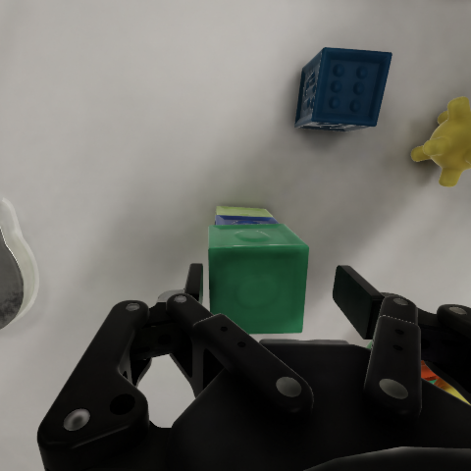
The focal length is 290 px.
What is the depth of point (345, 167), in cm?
29.7
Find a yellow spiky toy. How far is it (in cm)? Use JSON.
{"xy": [459, 128], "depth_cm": 24.4}
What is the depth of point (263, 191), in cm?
30.3
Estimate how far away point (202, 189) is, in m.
0.302
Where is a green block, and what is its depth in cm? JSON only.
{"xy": [273, 257], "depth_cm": 15.3}
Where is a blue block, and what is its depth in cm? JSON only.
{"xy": [339, 103], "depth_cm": 23.0}
